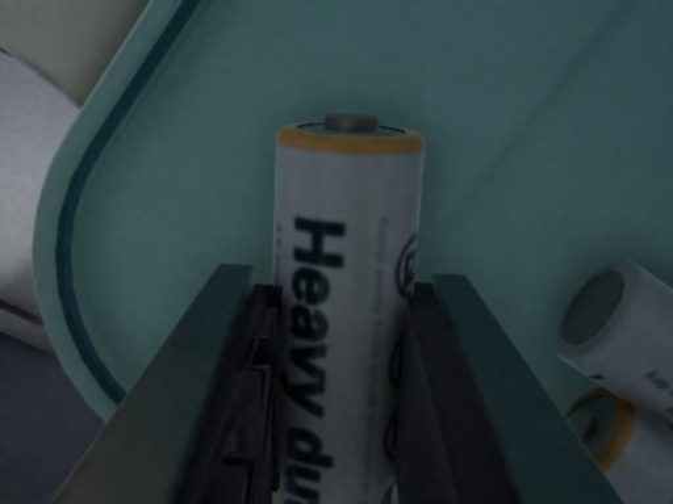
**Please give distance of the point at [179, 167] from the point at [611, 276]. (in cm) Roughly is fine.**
The distance is about 5 cm.

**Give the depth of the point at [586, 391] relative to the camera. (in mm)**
It's 106 mm away.

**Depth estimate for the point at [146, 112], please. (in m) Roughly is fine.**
Around 0.09 m.

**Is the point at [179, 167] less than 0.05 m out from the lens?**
no

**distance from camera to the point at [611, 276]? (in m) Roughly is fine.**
0.10 m from the camera.

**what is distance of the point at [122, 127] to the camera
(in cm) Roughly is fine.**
It's roughly 9 cm from the lens.

